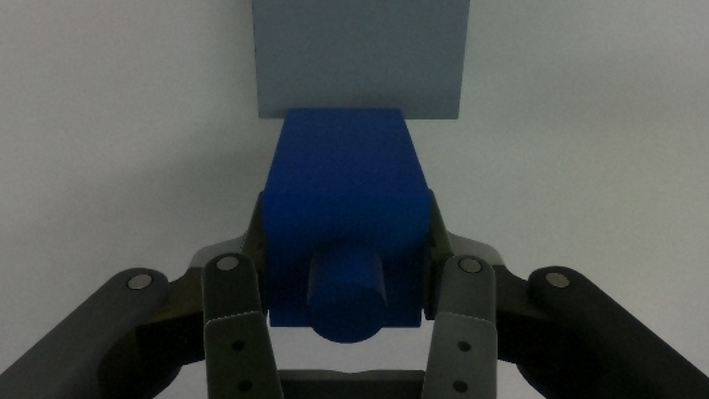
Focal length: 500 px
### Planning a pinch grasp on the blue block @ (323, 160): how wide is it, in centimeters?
4.4

